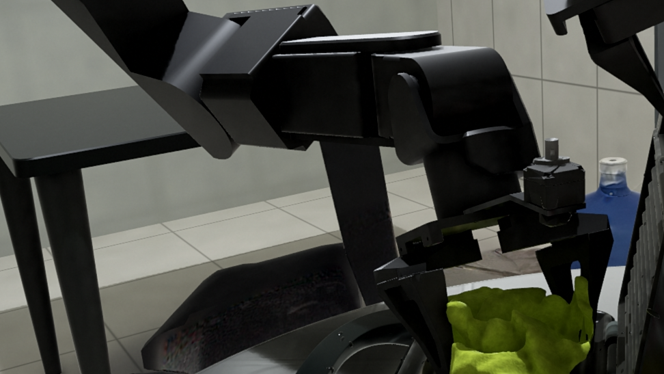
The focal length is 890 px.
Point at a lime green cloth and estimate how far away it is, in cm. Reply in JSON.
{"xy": [517, 341], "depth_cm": 54.0}
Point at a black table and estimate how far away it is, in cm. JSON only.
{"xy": [46, 156], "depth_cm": 161.2}
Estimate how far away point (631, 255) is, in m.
0.622
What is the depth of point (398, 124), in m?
0.578
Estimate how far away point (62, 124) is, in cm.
192.3
